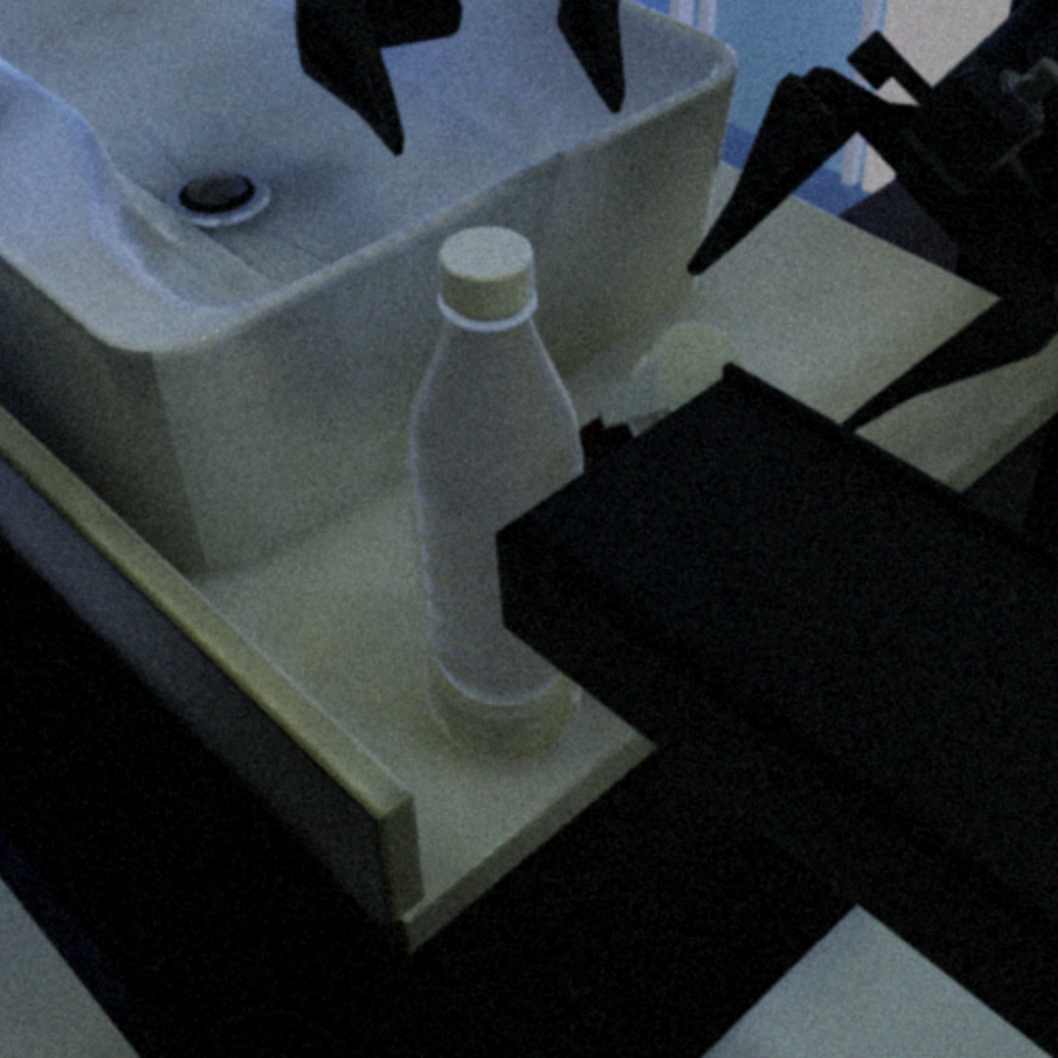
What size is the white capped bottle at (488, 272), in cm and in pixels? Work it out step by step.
True span ≈ 2.9 cm
Endpoints: (439, 272), (533, 272)
Apparent span = 533 - 439 = 94 px
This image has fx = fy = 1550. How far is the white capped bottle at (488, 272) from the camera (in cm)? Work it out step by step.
Depth = focal length * true span / apparent span = 1550 * 2.9 / 94 = 47.8 cm
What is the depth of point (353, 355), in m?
0.665
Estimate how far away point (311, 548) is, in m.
0.701
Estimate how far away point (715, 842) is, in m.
0.774
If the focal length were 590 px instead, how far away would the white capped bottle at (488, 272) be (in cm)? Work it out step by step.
Depth = focal length * true span / apparent span = 590 * 2.9 / 94 = 18.2 cm
